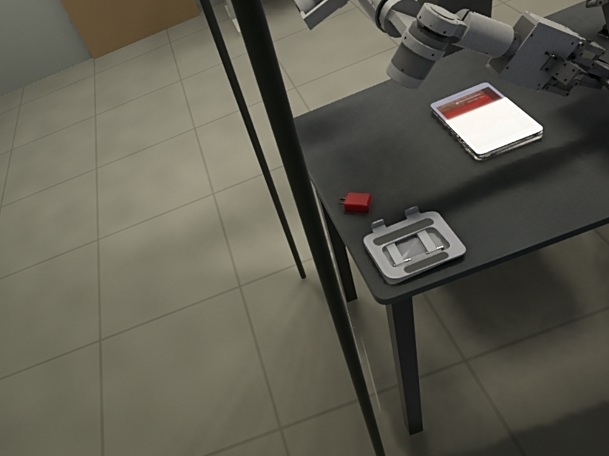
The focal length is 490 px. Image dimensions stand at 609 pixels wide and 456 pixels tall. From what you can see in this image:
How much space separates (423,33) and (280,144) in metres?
0.37

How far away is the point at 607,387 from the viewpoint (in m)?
1.38

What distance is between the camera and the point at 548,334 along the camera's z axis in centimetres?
150.8

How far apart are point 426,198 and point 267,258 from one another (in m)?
1.07

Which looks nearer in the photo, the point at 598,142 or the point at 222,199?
the point at 598,142

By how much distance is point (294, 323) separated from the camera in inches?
67.42

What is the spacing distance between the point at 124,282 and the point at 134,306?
0.16 metres

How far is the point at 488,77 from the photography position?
1.17m

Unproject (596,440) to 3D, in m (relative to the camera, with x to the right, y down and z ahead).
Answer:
(0.747, 0.550, 1.290)

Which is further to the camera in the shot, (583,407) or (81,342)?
(81,342)

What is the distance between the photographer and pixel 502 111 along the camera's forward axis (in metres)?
1.05

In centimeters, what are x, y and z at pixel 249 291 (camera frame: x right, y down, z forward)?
(-21.6, 24.7, 185.4)

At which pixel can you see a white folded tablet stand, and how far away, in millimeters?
(394,252), 874 millimeters

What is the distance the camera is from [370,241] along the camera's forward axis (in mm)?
897

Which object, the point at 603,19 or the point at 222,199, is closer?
the point at 603,19

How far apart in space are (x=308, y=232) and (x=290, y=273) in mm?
1338

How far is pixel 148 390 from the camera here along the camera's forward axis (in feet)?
5.39

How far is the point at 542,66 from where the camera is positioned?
0.82 metres
